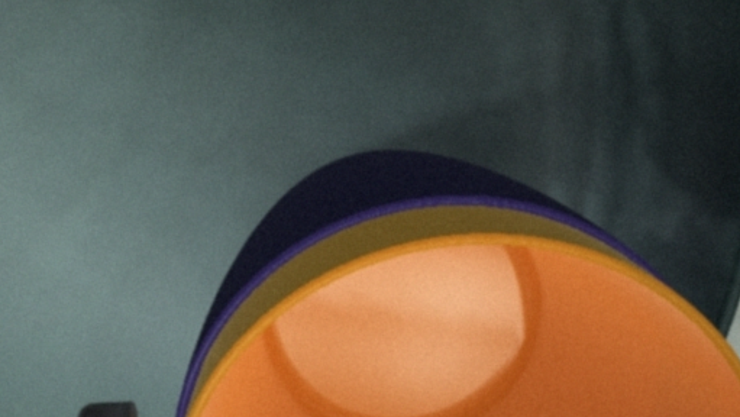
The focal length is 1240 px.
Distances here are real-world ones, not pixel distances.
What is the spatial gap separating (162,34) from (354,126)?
1.63 inches

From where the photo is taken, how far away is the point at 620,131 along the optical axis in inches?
9.73

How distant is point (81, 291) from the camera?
0.814 feet

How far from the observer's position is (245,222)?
24.8 cm

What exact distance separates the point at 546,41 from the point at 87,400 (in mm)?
118

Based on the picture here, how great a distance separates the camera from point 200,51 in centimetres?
23.7

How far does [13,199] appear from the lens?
0.790 feet

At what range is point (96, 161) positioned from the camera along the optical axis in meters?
0.241

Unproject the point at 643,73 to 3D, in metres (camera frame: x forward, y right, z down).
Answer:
(0.241, 0.051, -0.025)

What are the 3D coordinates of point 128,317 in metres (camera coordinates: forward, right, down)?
(0.251, -0.050, 0.022)

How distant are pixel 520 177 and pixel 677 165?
0.030 meters

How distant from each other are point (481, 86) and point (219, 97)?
0.051 m

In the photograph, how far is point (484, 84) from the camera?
0.246 meters

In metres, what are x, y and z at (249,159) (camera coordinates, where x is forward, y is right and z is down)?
(0.245, -0.024, -0.010)

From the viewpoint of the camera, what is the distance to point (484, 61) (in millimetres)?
245

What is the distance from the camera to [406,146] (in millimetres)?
248
